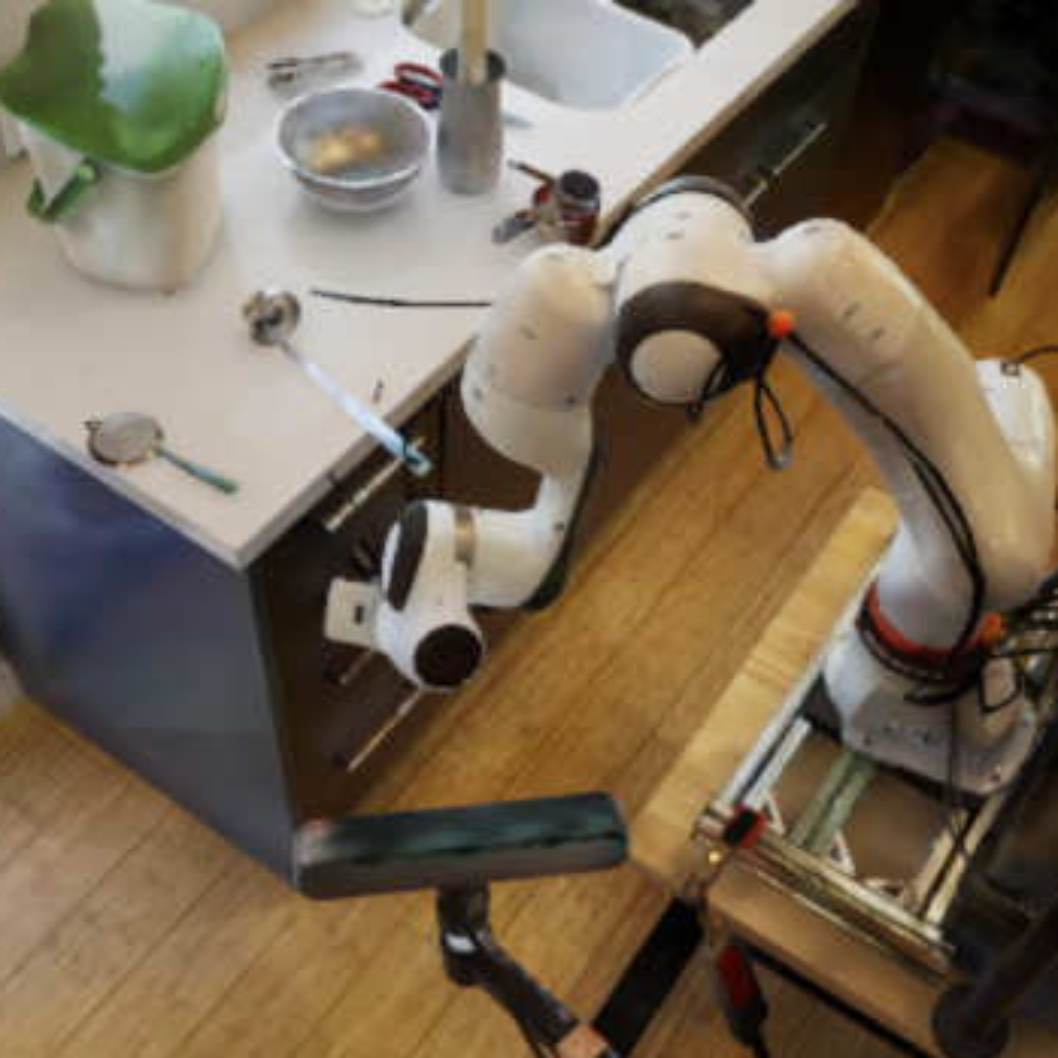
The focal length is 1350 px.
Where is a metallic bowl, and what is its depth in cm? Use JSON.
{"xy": [331, 162], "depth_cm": 170.9}
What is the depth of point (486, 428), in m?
1.143
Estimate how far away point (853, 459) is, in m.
2.722
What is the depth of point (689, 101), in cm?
185.1
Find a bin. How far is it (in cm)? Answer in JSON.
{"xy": [116, 107], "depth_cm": 138.2}
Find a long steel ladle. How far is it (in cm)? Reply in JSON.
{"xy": [274, 322], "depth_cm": 152.4}
